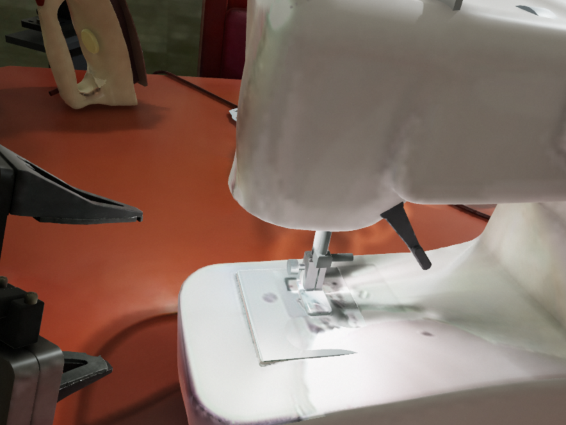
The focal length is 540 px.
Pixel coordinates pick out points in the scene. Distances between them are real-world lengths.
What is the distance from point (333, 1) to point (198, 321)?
19.7cm

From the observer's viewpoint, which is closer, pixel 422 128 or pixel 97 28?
pixel 422 128

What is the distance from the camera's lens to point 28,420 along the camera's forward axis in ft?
0.678

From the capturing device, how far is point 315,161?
0.240 meters

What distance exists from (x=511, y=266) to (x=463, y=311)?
7.0cm

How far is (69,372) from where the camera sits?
30.4cm

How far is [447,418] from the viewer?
1.002 feet

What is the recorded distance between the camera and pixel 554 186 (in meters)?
0.255

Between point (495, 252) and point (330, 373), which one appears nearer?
point (330, 373)

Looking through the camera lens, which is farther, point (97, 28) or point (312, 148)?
point (97, 28)

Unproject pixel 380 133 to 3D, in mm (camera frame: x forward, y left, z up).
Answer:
(233, -42, 34)

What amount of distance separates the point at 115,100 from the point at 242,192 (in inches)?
22.86

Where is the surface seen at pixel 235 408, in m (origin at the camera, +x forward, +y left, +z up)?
(0.271, 0.024, -0.097)

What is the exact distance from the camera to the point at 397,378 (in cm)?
29.8

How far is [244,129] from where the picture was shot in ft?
0.785

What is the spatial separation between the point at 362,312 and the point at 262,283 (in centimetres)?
6.6

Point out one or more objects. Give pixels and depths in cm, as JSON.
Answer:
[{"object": "clothes iron", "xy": [94, 25], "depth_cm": 72.6}]

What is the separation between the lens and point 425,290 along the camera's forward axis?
0.371 meters
